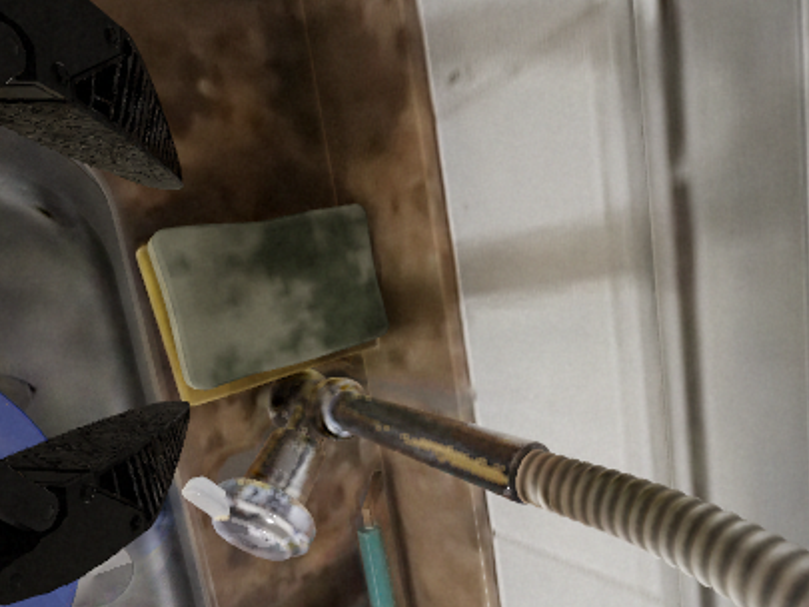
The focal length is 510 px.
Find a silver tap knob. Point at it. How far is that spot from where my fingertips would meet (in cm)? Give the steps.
Where the fingertips would meet: at (185, 298), depth: about 19.4 cm
Silver tap knob: at (260, 520), depth: about 21.1 cm
Forward = object depth - fingertip depth = 21.1 - 19.4 = 1.7 cm
Right of the fingertips: about 2.3 cm
Down from the fingertips: about 8.8 cm
Total distance = sqrt(forward^2 + right^2 + down^2) = sqrt(1.7^2 + 2.3^2 + 8.8^2) = 9.3 cm
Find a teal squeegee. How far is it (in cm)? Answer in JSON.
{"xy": [382, 570], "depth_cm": 29.6}
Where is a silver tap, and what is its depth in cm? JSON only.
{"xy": [300, 434], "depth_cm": 24.3}
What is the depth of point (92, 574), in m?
0.357
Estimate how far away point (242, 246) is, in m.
0.231
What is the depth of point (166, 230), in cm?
21.3
